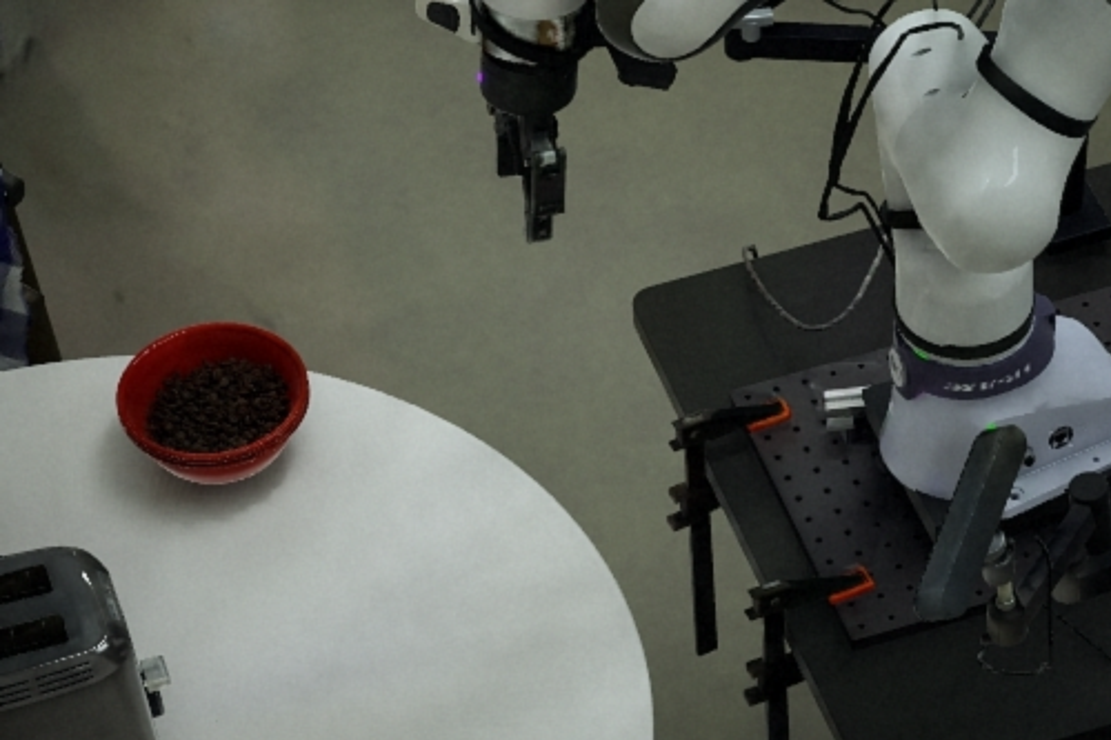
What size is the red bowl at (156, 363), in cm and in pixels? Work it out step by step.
True size ~ 16.5 cm
Edge pixels: (115, 391), (306, 391)
Size in the image = 306 - 115 = 191 px
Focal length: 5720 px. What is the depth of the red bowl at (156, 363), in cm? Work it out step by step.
Depth = focal length * true size / size in the image = 5720 * 16.5 / 191 = 494.1 cm
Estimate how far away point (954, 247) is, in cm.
438.0
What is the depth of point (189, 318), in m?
6.15
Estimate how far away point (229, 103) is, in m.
6.38
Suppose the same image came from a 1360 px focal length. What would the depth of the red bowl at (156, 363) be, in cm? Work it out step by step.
Depth = focal length * true size / size in the image = 1360 * 16.5 / 191 = 117.5 cm
